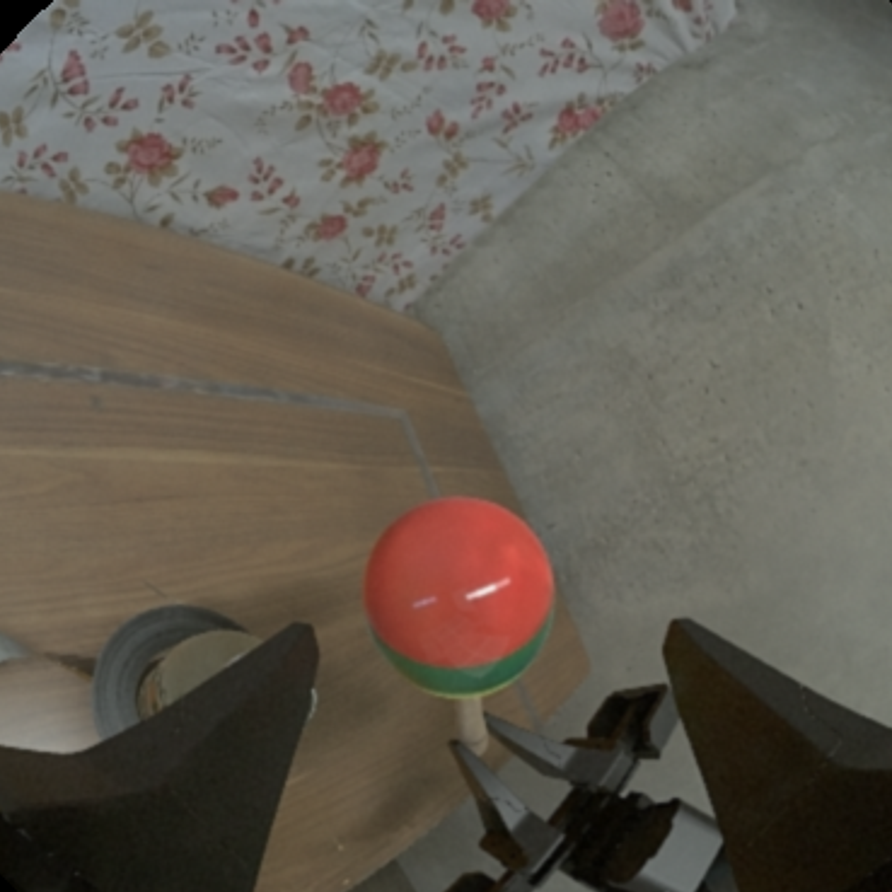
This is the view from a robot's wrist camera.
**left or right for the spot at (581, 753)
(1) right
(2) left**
(1) right

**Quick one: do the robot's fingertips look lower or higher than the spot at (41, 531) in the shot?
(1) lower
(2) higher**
(1) lower

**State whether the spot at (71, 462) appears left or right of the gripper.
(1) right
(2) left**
(2) left

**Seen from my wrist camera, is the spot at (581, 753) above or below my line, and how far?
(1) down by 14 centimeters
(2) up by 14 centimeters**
(1) down by 14 centimeters

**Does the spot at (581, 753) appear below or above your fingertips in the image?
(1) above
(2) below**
(2) below

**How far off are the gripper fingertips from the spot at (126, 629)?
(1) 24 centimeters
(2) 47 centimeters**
(1) 24 centimeters

